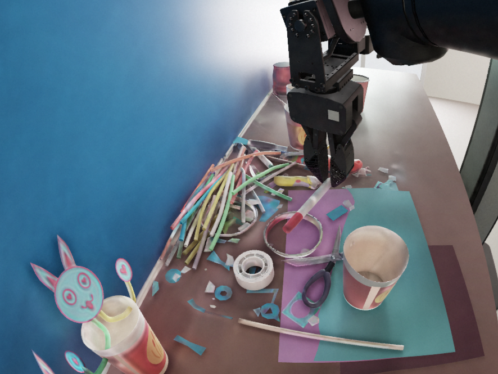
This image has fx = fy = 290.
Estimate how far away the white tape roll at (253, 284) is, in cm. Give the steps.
True size ~ 5.0 cm
Edges: (235, 276), (272, 263)
Apparent size = sqrt((272 - 235)**2 + (276 - 263)**2) = 39 px
Distance = focal length * true size / apparent size = 290 * 5.0 / 39 = 37.2 cm
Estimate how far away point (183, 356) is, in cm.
28.4
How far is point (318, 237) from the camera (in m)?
0.422
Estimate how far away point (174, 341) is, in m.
0.298
